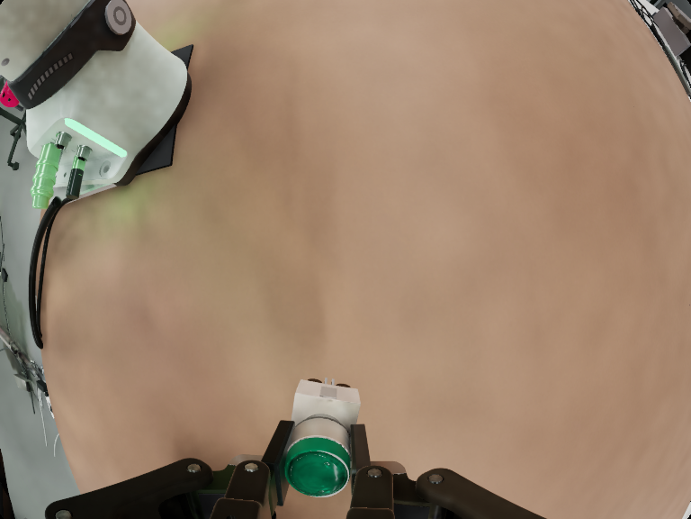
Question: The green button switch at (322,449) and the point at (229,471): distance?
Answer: 34 millimeters

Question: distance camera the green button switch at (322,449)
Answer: 91 millimeters

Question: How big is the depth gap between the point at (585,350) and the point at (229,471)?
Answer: 133 millimeters

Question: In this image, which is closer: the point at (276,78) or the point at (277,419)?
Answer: The point at (277,419)

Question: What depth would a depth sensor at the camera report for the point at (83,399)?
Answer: 213 millimeters

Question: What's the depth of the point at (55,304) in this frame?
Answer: 224 millimeters

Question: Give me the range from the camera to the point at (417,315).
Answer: 219 millimeters

